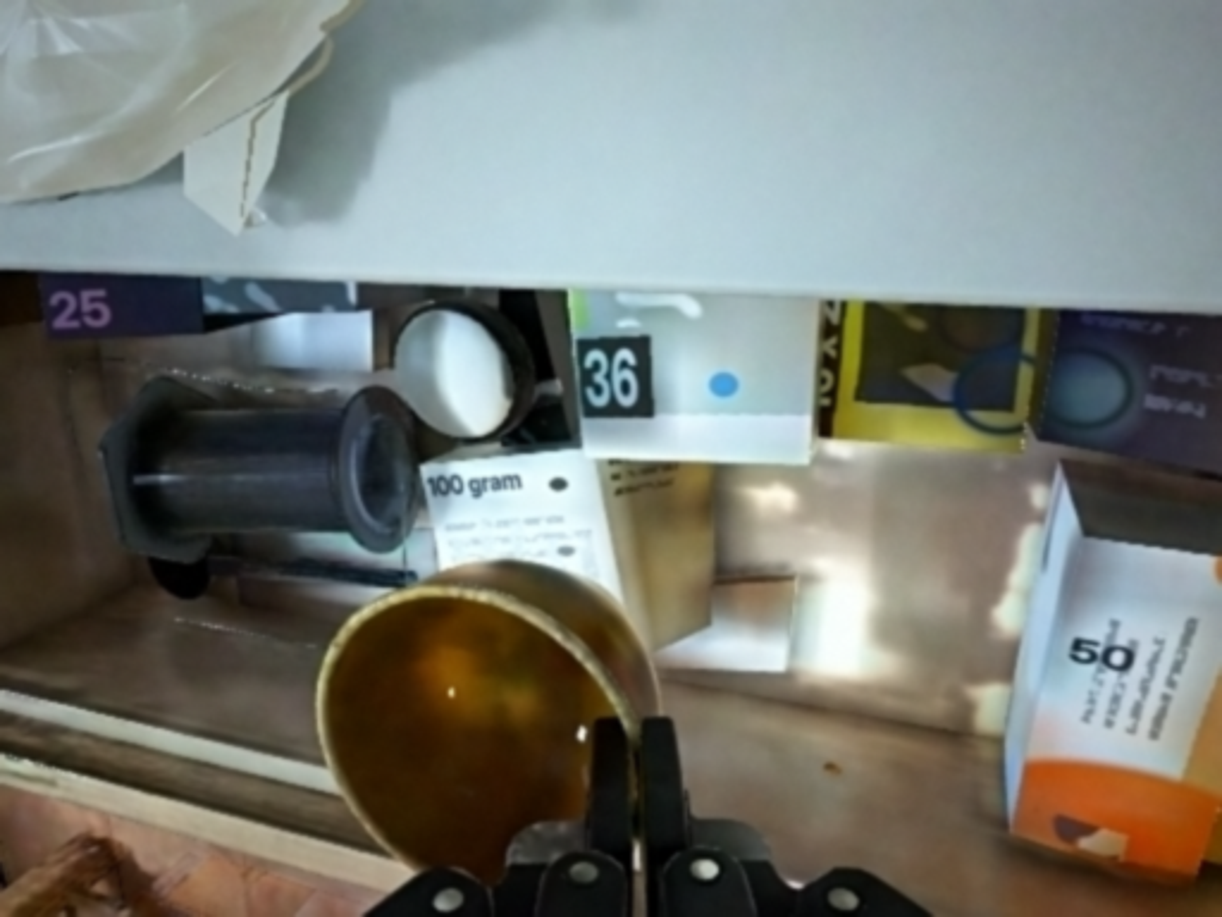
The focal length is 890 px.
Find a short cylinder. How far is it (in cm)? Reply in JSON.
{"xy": [483, 383], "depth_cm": 38.6}
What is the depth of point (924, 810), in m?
0.372
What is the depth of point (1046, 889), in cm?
33.0
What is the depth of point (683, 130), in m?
0.196
